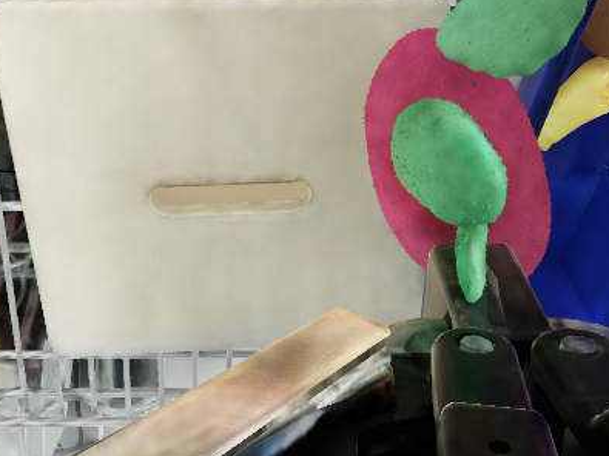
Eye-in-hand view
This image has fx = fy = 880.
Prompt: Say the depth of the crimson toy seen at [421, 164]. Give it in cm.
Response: Around 14.0 centimeters

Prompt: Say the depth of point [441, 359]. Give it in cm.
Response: Around 11.8 centimeters

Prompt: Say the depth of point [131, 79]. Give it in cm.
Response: Around 29.3 centimeters

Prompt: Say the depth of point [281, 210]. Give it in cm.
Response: Around 32.9 centimeters

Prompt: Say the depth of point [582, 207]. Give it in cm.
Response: Around 46.7 centimeters

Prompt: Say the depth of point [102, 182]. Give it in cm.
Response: Around 31.4 centimeters

